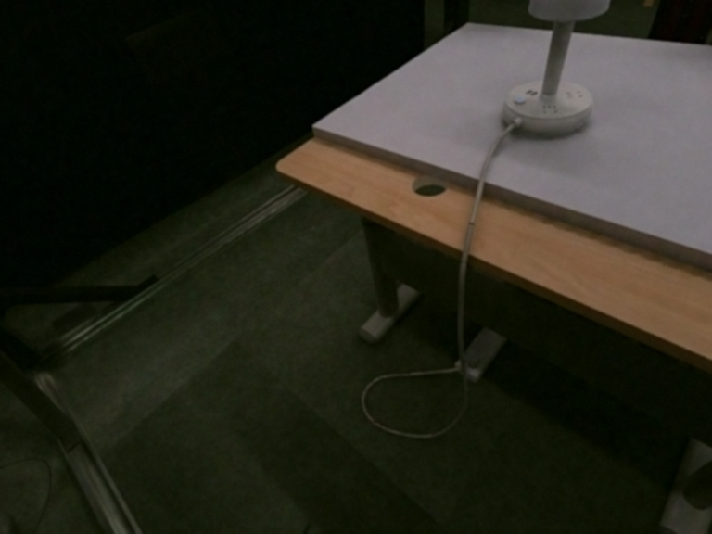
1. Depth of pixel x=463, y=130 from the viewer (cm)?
Approx. 60.3 cm.
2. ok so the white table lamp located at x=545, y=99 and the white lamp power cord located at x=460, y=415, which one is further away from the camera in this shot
The white lamp power cord.
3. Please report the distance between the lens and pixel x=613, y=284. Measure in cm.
Approx. 40.4 cm.
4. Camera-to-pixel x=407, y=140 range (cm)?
Approx. 60.7 cm.
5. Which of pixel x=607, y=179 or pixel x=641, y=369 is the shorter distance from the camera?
Pixel x=607, y=179.
